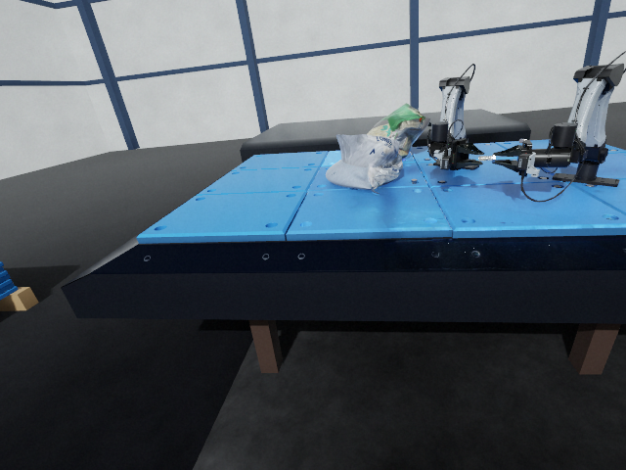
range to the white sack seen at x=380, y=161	127 centimeters.
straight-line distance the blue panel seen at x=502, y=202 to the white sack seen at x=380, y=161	47 centimeters.
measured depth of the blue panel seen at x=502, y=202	105 centimeters.
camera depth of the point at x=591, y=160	109 centimeters.
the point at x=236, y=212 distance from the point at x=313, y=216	30 centimeters.
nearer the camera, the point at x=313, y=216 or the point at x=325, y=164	The point at x=313, y=216.
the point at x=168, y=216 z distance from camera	124 centimeters.
